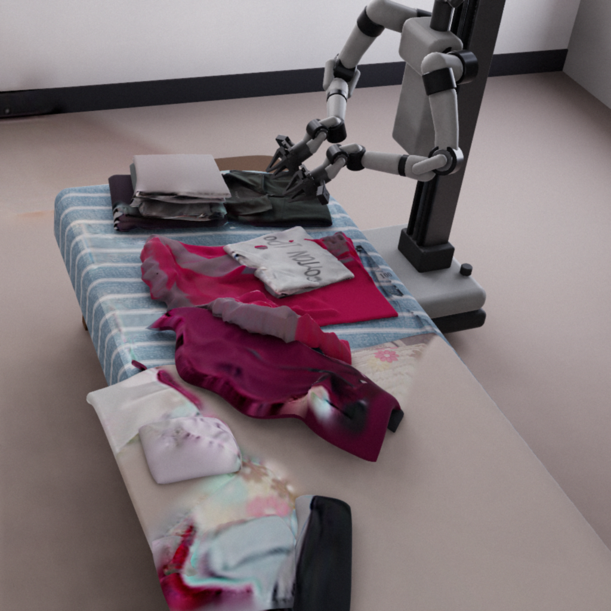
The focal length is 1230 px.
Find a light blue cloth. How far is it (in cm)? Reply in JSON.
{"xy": [265, 551], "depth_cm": 261.5}
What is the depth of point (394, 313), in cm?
348.6
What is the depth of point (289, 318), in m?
3.168
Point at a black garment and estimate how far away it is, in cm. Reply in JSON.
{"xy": [322, 565], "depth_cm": 257.9}
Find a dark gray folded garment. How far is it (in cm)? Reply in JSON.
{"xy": [218, 209], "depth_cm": 370.8}
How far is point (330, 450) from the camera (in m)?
2.962
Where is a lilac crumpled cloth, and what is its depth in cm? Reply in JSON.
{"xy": [199, 453], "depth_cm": 278.4}
